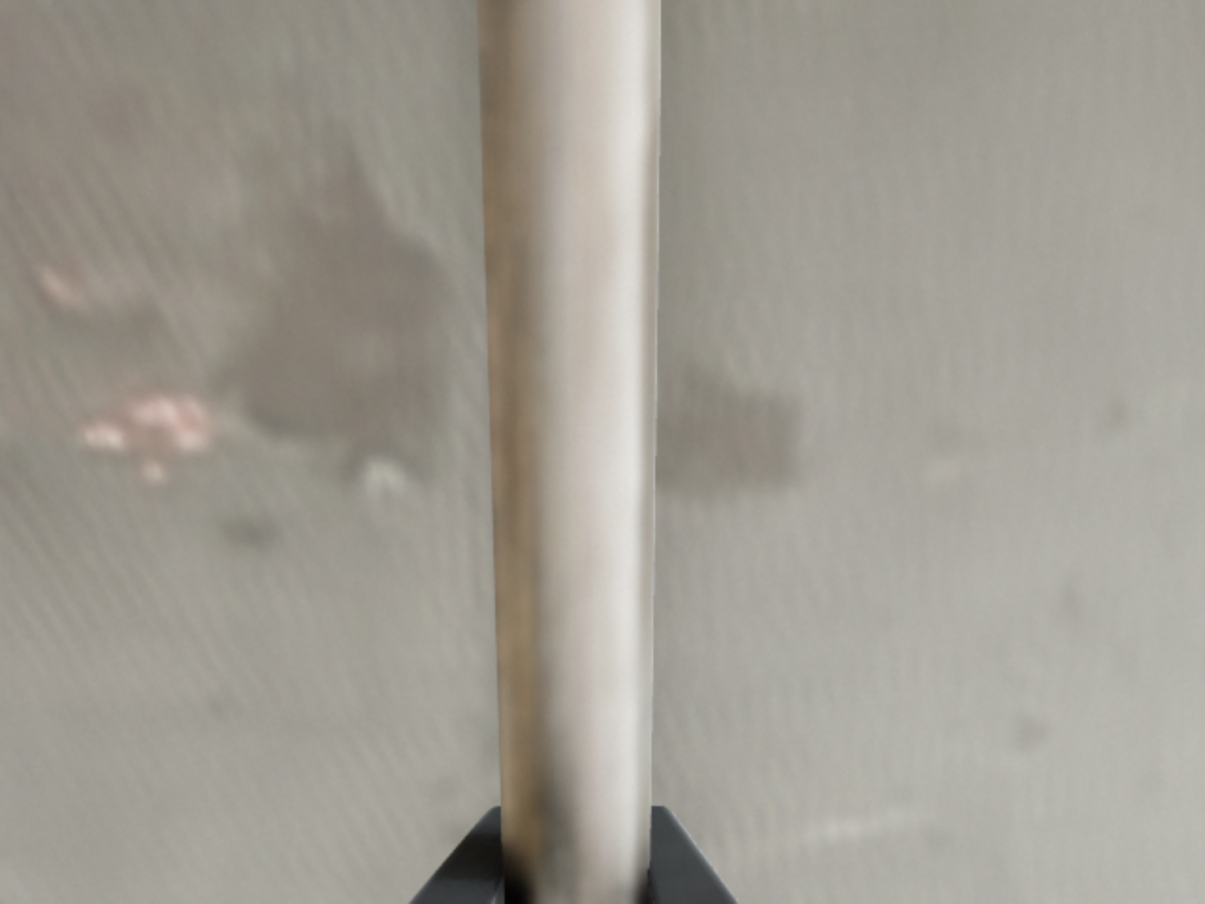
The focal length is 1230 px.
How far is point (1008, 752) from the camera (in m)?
0.162
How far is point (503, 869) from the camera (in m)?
0.107
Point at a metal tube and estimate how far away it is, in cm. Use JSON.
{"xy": [569, 72], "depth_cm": 8.4}
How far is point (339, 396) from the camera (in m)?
0.149
